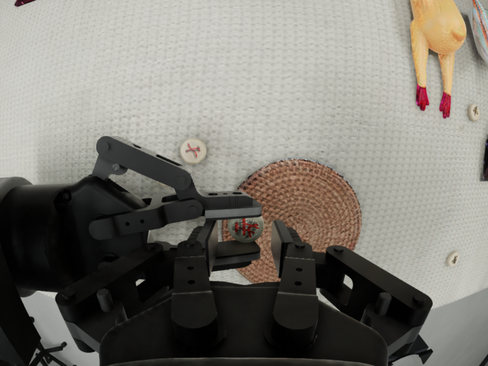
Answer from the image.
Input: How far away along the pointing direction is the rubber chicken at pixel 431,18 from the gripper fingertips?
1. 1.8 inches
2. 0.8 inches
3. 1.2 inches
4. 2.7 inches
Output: 1
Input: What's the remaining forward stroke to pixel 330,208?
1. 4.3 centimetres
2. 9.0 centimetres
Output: 2
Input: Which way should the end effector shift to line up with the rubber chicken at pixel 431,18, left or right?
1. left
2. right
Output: 2
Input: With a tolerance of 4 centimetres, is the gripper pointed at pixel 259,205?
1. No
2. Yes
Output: 2
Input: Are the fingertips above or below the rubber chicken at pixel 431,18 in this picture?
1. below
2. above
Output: 1
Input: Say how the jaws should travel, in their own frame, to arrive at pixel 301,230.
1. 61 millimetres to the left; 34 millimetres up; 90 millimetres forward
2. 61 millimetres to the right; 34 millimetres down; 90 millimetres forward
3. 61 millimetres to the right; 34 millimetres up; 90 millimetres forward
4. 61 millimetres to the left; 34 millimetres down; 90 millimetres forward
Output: 2
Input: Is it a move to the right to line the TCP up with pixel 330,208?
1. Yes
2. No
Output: 1
